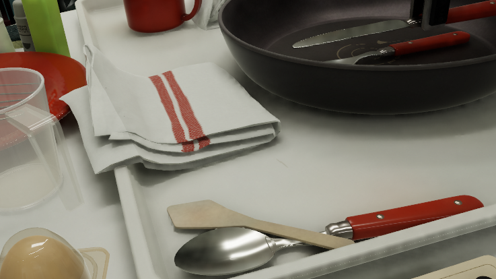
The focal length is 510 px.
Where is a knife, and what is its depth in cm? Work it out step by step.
Position in the image: (374, 27)
Endpoints: (292, 45), (421, 20)
Size in the image = √((421 - 292)² + (45 - 20)²) = 131 px
Actual size ≈ 12.2 cm
Distance from the camera = focal length · actual size / size in the image = 510 · 12.2 / 131 = 47.5 cm
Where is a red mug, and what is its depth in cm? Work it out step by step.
Position in the image: (143, 0)
Endpoints: (123, 3), (201, 3)
Size in the image = 201 - 123 = 78 px
Actual size ≈ 10.1 cm
Distance from the camera = focal length · actual size / size in the image = 510 · 10.1 / 78 = 66.0 cm
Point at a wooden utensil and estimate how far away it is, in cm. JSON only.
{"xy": [218, 213], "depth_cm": 34.1}
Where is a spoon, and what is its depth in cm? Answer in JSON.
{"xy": [231, 251], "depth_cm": 31.3}
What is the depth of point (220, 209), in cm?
34.5
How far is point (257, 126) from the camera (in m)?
0.411
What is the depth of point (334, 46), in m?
0.556
